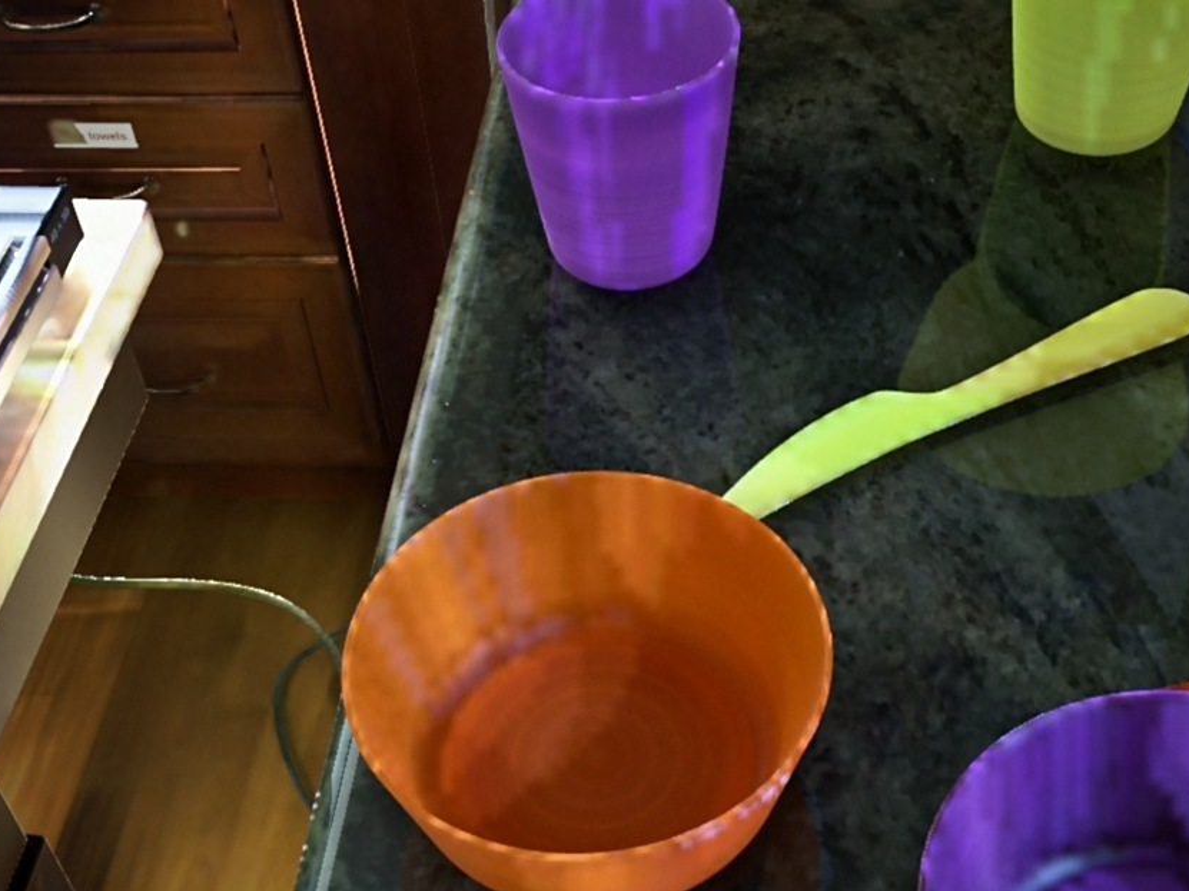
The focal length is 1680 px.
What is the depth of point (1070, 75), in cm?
57.5
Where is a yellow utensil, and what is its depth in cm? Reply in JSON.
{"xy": [1159, 311], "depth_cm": 53.4}
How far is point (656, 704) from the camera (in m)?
0.45
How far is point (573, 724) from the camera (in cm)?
44.7
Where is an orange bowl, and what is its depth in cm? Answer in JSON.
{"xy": [620, 611], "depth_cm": 46.7}
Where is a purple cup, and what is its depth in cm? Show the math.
Pixel: (610, 90)
Endpoints: (521, 145), (726, 145)
Size in pixels = 726 - 521 = 205 px
Actual size ≈ 6.6 cm
Depth = focal length · actual size / size in pixels = 1680 · 6.6 / 205 = 54.1 cm
